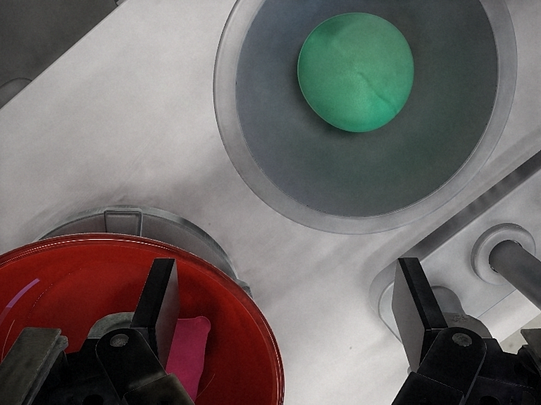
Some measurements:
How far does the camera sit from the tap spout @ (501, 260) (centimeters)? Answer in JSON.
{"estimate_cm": 29.7}
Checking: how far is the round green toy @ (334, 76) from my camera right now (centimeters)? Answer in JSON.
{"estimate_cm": 28.9}
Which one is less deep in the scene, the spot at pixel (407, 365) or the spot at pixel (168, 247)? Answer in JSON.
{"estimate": "spot at pixel (168, 247)"}
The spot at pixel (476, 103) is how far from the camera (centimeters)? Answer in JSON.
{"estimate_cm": 31.3}
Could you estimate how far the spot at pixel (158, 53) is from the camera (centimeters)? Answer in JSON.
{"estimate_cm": 26.6}
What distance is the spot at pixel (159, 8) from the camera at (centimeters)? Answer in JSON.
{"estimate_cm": 26.0}
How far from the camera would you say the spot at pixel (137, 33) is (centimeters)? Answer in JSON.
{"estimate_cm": 26.2}
